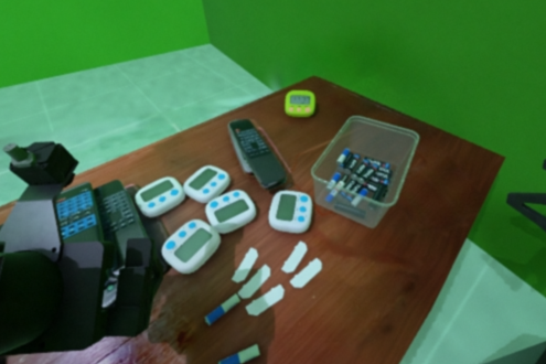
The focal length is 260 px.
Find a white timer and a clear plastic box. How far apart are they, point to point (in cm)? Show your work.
White timer: at (242, 210), depth ≈ 40.9 cm
Clear plastic box: at (368, 141), depth ≈ 51.0 cm
Difference across the image ≈ 26.7 cm
Depth difference = 51.0 - 40.9 = 10.1 cm
Distance = √(difference across the image² + depth difference²) = √(26.7² + 10.1²) = 28.5 cm
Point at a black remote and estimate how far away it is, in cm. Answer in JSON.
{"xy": [258, 151], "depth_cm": 48.2}
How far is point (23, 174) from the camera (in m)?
0.180
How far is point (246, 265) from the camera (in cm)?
36.0
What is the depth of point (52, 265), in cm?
16.9
